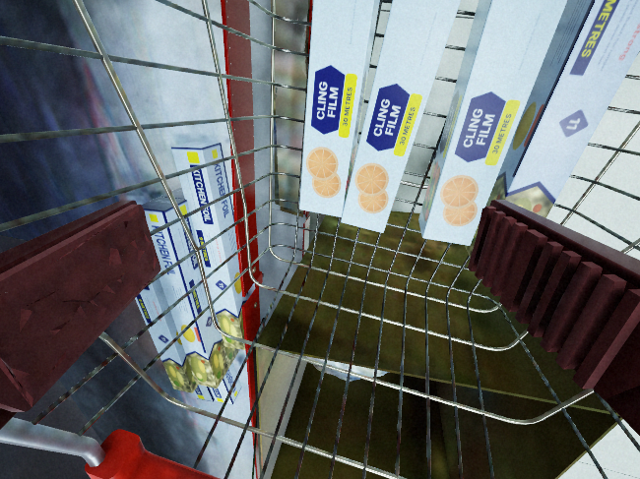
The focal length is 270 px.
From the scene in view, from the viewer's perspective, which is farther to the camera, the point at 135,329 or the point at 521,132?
the point at 135,329

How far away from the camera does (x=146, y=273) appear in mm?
74

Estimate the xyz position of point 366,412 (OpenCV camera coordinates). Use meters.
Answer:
(0.129, 0.474, 0.733)

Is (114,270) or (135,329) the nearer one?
(114,270)

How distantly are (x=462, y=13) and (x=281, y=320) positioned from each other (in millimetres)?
362

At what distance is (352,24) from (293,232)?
0.54 metres

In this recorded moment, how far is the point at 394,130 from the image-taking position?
217 mm

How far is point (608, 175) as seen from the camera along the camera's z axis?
1.819ft

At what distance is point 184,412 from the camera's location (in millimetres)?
687

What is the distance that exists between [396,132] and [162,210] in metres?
0.25

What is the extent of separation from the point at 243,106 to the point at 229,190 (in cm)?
10.4

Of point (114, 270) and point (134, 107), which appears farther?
point (134, 107)

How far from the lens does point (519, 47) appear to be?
0.583 feet

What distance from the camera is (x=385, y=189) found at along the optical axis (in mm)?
241

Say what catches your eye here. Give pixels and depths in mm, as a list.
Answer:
- cling film box (341, 107): 219 mm

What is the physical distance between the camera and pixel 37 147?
15.44 inches

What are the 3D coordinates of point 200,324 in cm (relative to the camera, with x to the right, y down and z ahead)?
(-16.7, 11.9, 38.1)

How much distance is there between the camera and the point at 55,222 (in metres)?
0.46
